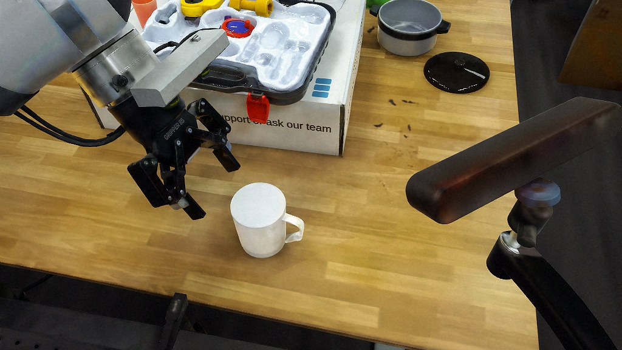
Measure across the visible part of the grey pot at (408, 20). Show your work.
Physical size ≈ 13.7 cm
Opposite edges: (377, 28), (450, 28)
Size in the image = 450 - 377 = 73 px
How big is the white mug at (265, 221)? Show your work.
Physical size ≈ 10.2 cm
Opposite edges: (245, 186), (281, 249)
Size in the image = √((281 - 245)² + (249 - 186)²) = 73 px
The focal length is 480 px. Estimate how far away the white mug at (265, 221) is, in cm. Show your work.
Distance = focal length × physical size / size in the image = 480 × 10.2 / 73 = 67.1 cm
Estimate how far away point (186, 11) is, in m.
0.770
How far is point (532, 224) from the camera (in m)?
0.358
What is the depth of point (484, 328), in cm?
59.8
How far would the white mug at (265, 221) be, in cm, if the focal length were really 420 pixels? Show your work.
Distance = focal length × physical size / size in the image = 420 × 10.2 / 73 = 58.7 cm
